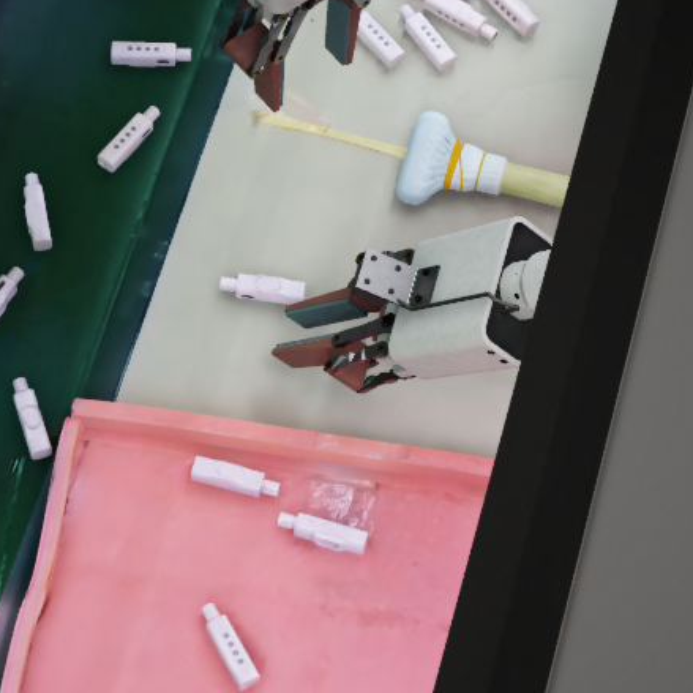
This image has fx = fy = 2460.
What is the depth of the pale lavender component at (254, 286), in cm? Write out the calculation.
Real size ~ 5.7 cm
Edges: (219, 282), (304, 293)
Size in pixels = sqrt((304 - 219)**2 + (293 - 282)**2) = 86 px
Distance = focal length * real size / size in pixels = 2460 * 5.7 / 86 = 163.0 cm
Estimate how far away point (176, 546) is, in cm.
154.3
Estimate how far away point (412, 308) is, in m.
1.467
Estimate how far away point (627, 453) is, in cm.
69.3
